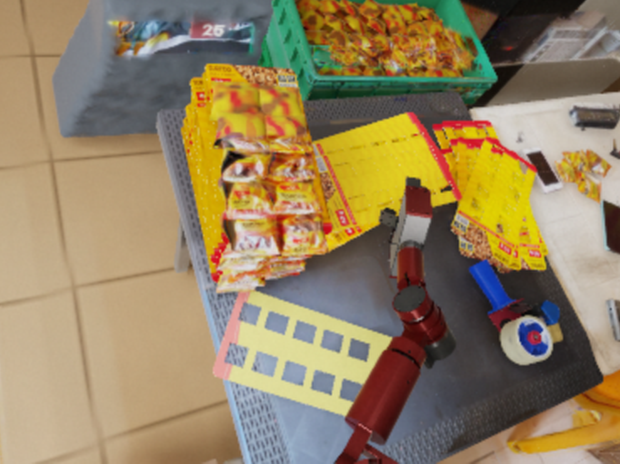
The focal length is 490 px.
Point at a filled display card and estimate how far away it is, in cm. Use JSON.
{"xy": [268, 178], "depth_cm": 77.1}
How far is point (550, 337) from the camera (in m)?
1.01
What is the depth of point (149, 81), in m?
1.56
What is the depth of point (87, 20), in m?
1.53
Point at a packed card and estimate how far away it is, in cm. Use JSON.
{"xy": [222, 248], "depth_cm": 77.9}
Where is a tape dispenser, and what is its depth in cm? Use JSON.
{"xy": [533, 345], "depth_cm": 99.1}
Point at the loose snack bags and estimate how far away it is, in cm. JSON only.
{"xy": [307, 4], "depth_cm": 140.1}
